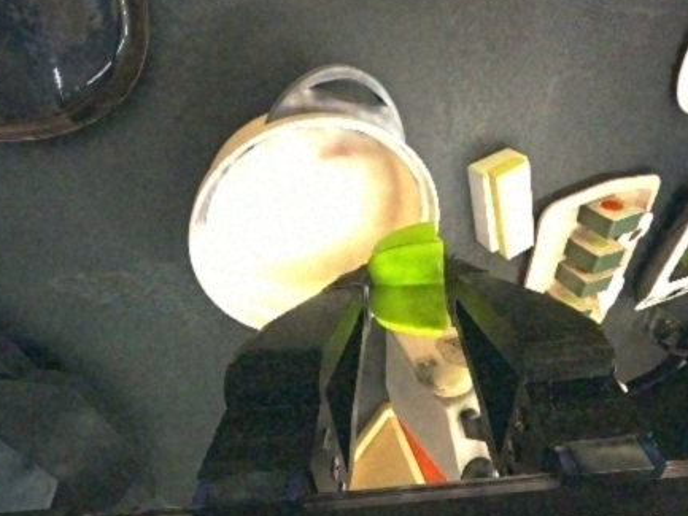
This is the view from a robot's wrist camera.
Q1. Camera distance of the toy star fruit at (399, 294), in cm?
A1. About 12.3cm

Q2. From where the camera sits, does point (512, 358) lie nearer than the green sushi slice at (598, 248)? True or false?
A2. True

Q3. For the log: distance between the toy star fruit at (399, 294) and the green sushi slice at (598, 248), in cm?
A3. About 26.3cm

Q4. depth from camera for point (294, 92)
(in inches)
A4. About 5.4in

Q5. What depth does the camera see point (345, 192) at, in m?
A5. About 0.216m

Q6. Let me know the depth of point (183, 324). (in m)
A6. About 0.244m

